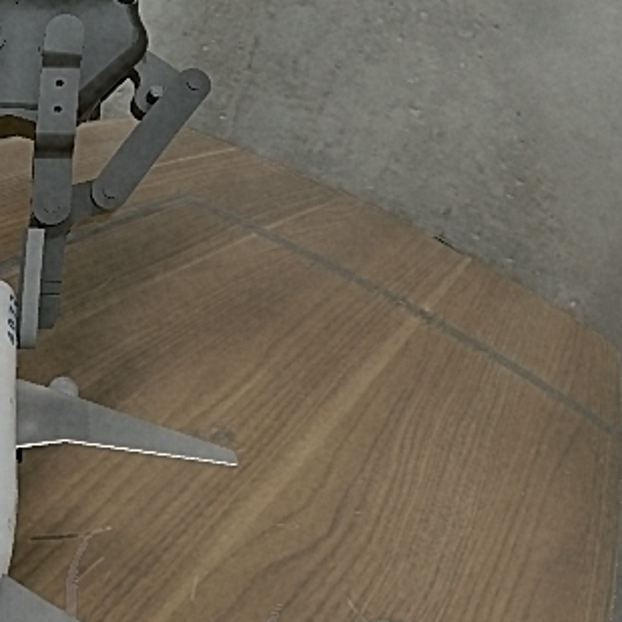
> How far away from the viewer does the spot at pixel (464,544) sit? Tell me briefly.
Its depth is about 31.0 cm.
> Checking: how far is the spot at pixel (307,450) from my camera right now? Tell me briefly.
33.4 cm, roughly.
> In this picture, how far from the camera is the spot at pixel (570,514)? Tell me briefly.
Close to 36.6 cm.
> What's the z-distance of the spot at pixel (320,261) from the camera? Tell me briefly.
It's about 56.0 cm away.
